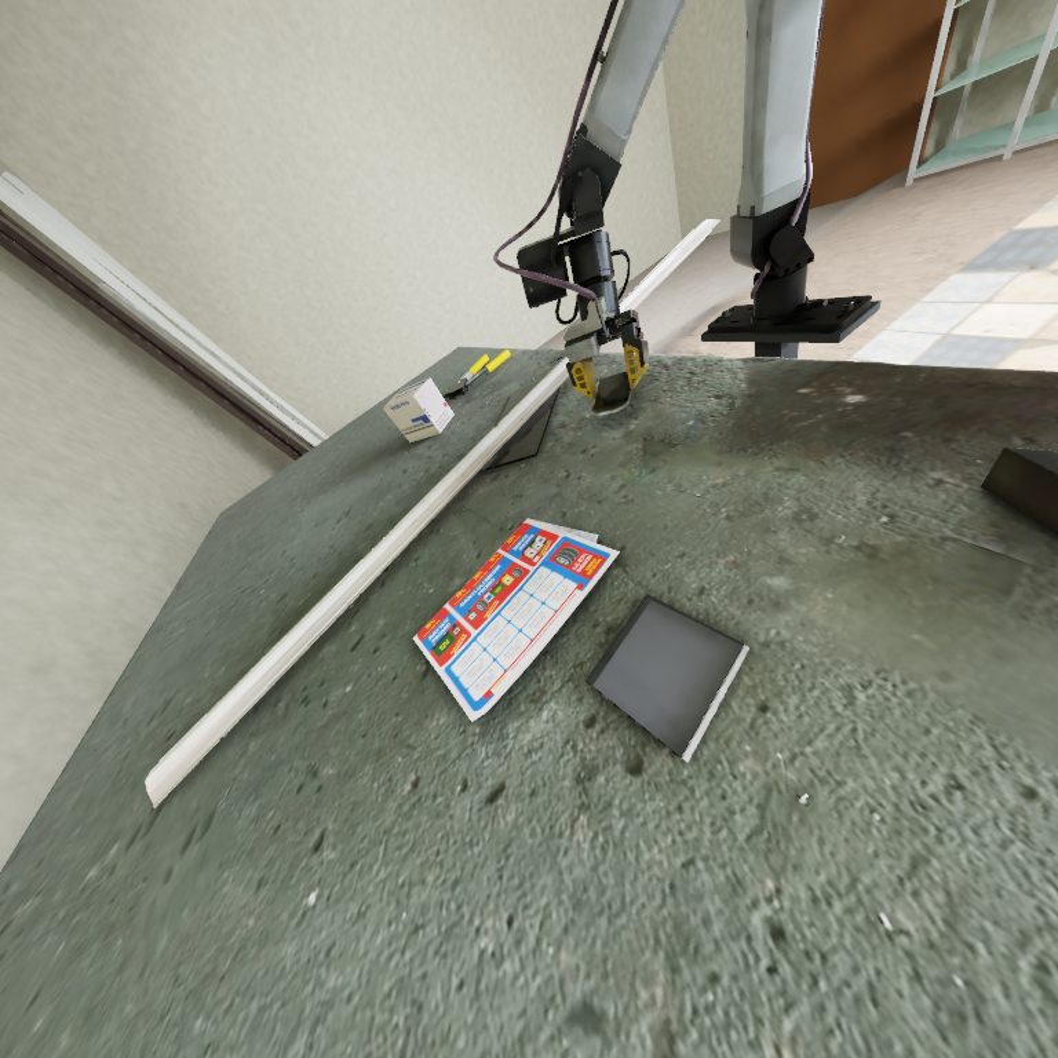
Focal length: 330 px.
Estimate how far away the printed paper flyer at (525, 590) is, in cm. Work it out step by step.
Real size ≈ 21.8 cm
Edge pixels: (444, 681), (580, 530)
Apparent size = √((580 - 444)² + (681 - 530)²) = 203 px
Depth = focal length · real size / apparent size = 330 · 21.8 / 203 = 35.4 cm
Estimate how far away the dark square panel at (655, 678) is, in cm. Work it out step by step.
Real size ≈ 9.1 cm
Edge pixels: (633, 720), (690, 617)
Apparent size = √((690 - 633)² + (720 - 617)²) = 118 px
Depth = focal length · real size / apparent size = 330 · 9.1 / 118 = 25.4 cm
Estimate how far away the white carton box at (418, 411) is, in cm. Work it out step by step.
Real size ≈ 14.4 cm
Edge pixels: (396, 427), (443, 396)
Apparent size = √((443 - 396)² + (427 - 396)²) = 56 px
Depth = focal length · real size / apparent size = 330 · 14.4 / 56 = 84.9 cm
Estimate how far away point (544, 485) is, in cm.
49.3
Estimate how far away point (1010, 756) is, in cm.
16.4
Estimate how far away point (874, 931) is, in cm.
14.9
